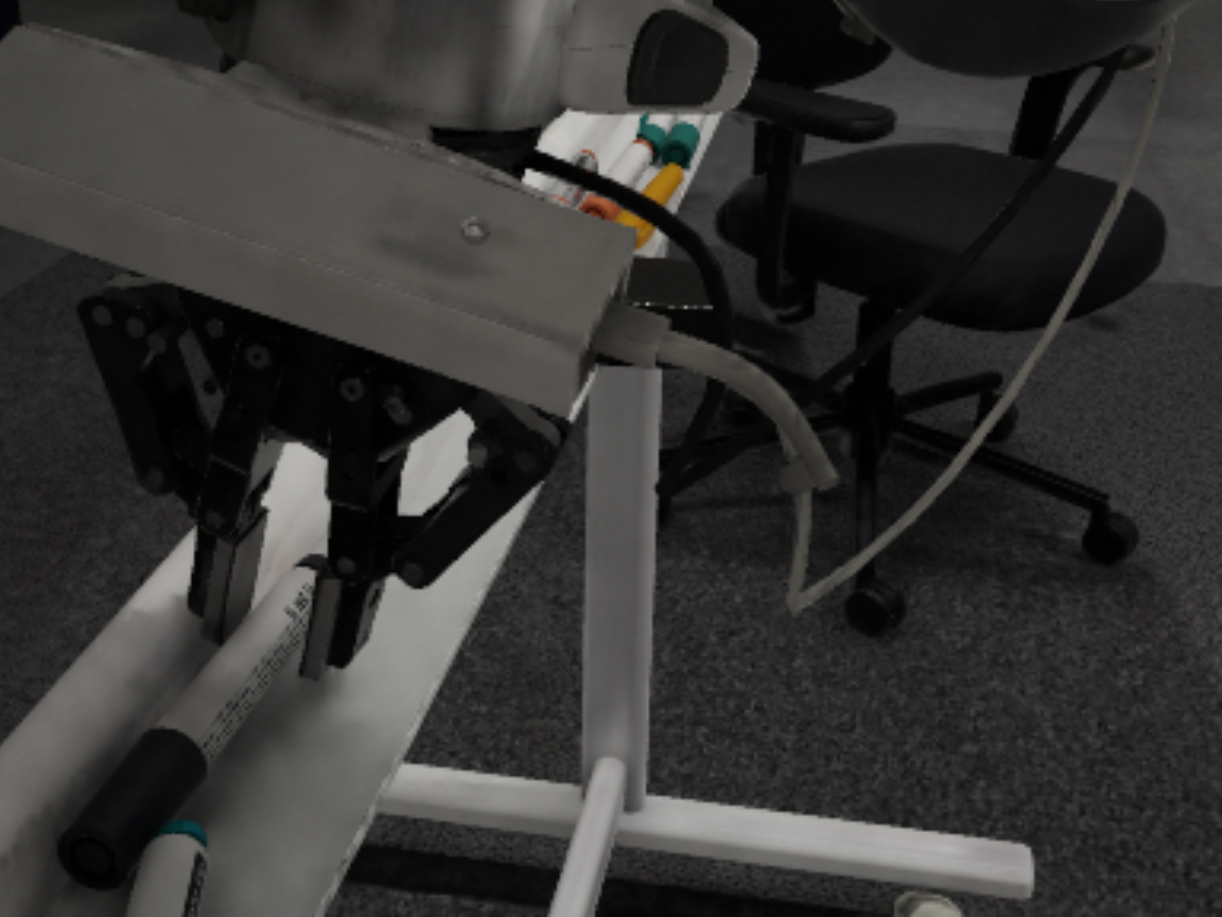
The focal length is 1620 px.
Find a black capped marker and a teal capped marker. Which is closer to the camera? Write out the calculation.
Black capped marker: pixel (237, 689), depth: about 43.7 cm
Teal capped marker: pixel (173, 883), depth: about 36.7 cm
Depths: 36.7 < 43.7
Closer to the camera: teal capped marker
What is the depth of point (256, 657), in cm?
45.0
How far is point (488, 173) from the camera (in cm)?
32.3
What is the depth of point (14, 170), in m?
0.304
